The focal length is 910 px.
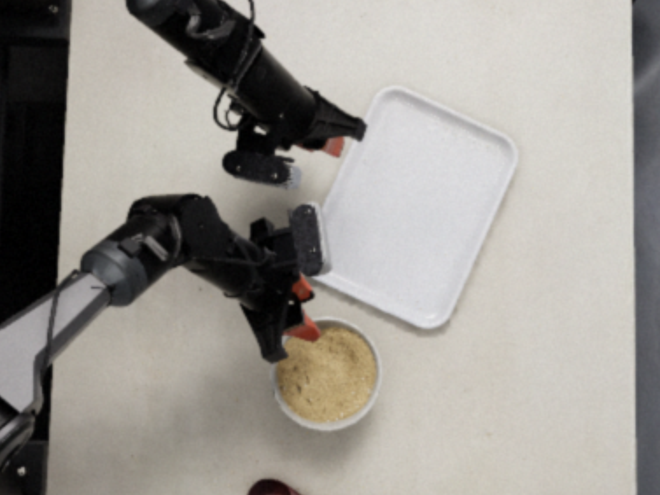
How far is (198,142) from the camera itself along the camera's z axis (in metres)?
1.104

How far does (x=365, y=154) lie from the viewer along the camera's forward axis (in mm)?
1106

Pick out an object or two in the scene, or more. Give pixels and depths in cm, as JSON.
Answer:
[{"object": "white bowl", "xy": [340, 324], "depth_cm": 103.3}, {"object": "millet", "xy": [284, 368], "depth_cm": 102.9}, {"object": "white tray", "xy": [400, 189], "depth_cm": 110.3}]

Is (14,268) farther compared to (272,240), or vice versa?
(14,268)

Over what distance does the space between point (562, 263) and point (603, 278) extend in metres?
0.054

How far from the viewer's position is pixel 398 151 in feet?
3.634

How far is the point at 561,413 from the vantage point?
1082mm

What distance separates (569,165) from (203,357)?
504mm

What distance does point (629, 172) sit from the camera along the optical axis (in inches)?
43.96

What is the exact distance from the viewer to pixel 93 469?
105.9cm

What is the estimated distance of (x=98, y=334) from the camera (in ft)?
3.529

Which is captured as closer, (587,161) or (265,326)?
(265,326)

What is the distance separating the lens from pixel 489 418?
1078mm

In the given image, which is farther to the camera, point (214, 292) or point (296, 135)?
point (214, 292)

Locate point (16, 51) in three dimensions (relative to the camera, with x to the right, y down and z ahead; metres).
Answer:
(-0.633, -0.396, 1.874)

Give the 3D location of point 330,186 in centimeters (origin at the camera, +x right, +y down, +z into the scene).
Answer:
(0.0, -7.4, 110.3)

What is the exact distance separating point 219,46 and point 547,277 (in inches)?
19.89

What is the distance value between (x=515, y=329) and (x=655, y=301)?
39.0cm
